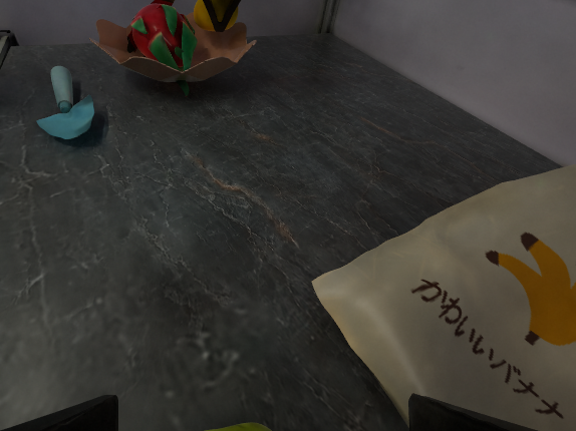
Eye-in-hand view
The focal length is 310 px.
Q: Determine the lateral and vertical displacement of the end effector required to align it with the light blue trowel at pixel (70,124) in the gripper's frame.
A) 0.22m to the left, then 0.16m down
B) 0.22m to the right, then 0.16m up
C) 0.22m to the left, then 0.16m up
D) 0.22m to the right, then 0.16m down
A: C
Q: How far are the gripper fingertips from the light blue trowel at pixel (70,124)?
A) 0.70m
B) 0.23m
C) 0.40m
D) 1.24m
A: C
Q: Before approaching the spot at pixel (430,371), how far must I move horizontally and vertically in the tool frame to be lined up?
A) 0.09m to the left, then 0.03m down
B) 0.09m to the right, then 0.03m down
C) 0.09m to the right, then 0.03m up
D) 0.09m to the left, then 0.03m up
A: B
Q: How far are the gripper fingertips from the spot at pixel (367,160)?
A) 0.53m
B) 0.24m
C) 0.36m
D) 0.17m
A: C
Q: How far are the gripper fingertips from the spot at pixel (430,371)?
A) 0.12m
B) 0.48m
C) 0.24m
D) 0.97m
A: A
